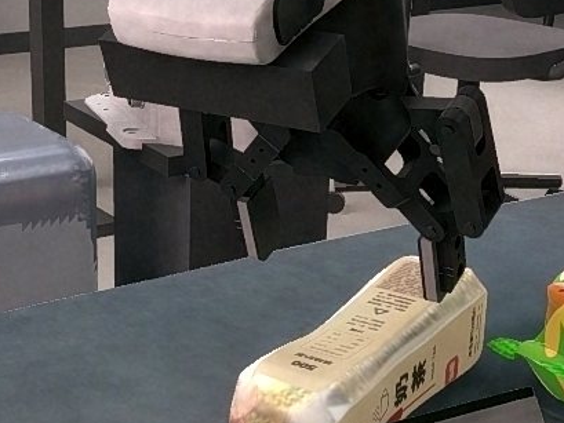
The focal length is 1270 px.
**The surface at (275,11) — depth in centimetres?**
42.5 cm, roughly.

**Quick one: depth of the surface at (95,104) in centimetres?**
Roughly 116.1 cm.

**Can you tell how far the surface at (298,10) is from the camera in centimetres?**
Roughly 43.9 cm from the viewpoint.

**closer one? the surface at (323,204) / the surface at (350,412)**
The closer one is the surface at (350,412).

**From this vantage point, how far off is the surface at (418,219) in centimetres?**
It's roughly 53.7 cm from the lens.

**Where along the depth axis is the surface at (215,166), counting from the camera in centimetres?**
Its depth is about 58.8 cm.

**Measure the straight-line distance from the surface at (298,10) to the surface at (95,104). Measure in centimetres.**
They're about 74.4 cm apart.

